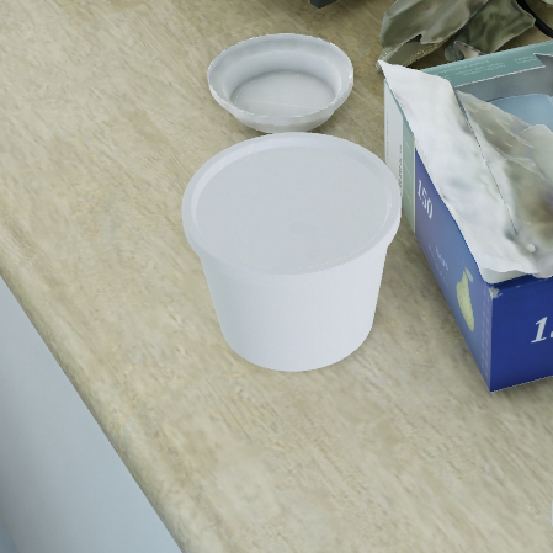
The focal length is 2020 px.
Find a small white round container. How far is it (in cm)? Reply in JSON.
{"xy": [248, 73], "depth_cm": 126.9}
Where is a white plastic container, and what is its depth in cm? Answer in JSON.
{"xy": [280, 259], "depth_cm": 102.6}
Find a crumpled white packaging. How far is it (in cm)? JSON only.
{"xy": [490, 123], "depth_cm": 107.4}
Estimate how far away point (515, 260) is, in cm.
100.3
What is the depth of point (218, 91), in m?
1.236
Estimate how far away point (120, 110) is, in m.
1.250
